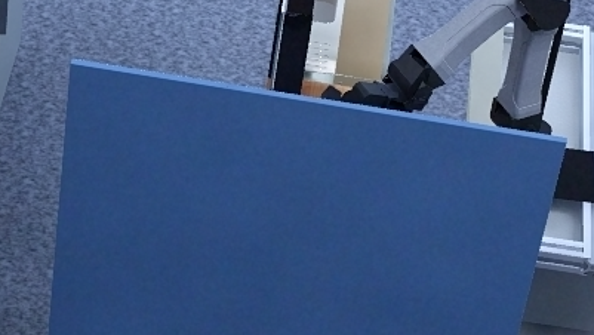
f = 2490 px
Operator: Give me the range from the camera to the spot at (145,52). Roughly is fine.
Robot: about 18 ft
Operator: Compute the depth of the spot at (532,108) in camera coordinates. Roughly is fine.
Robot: about 14 ft
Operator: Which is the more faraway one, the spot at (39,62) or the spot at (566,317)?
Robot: the spot at (39,62)
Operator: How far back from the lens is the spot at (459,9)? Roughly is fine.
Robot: about 18 ft
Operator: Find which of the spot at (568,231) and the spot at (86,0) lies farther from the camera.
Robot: the spot at (86,0)
